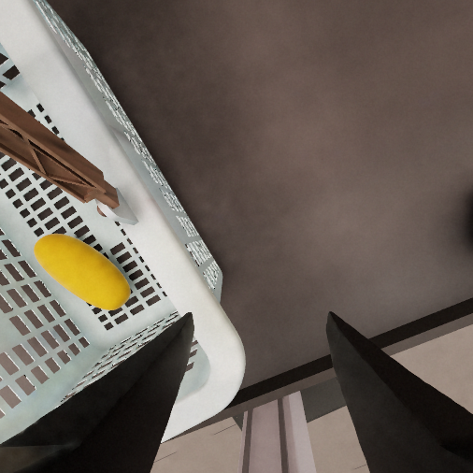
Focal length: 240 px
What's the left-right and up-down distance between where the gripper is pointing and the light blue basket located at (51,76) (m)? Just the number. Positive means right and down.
-0.097, -0.096
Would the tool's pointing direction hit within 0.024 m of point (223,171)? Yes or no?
No
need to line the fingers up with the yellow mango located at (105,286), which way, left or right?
left
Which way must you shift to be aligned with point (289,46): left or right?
right
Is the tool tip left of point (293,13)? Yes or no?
Yes
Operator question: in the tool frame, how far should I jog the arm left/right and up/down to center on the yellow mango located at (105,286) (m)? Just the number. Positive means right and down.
-0.184, 0.081
